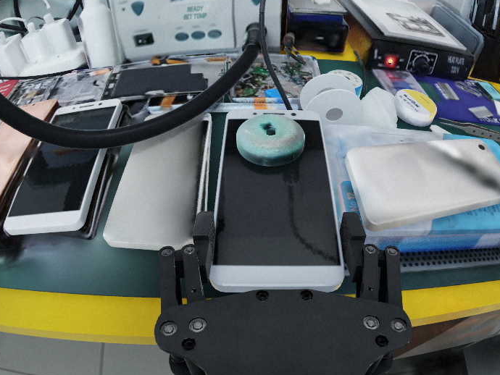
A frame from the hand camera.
Between the preheater plate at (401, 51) and the grey perforated mat at (470, 257), which lies closer to the gripper fingers?
the grey perforated mat
How far does the silver phone at (403, 188) sit from the gripper fingertips (cm)? Spell it out.
ten centimetres
